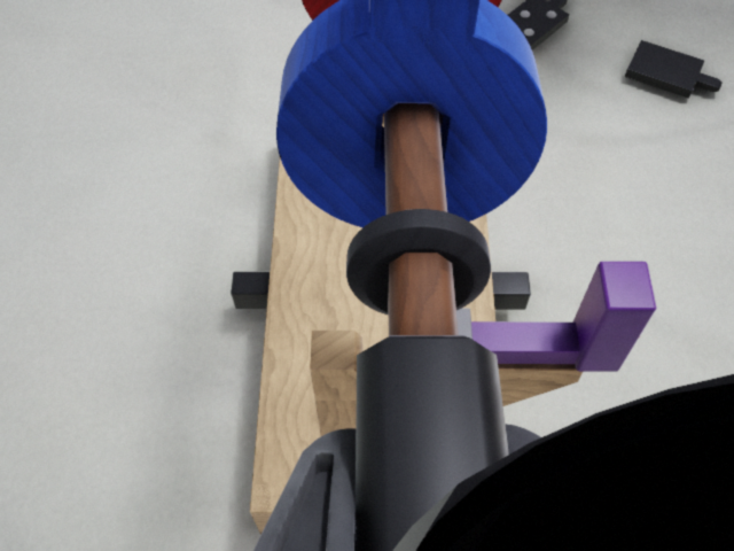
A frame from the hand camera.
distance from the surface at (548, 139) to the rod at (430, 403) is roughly 41.7 cm
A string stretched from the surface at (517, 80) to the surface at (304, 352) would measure 24.9 cm.
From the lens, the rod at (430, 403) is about 10.5 cm away.
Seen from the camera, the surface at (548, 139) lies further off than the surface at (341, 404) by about 25.9 cm.
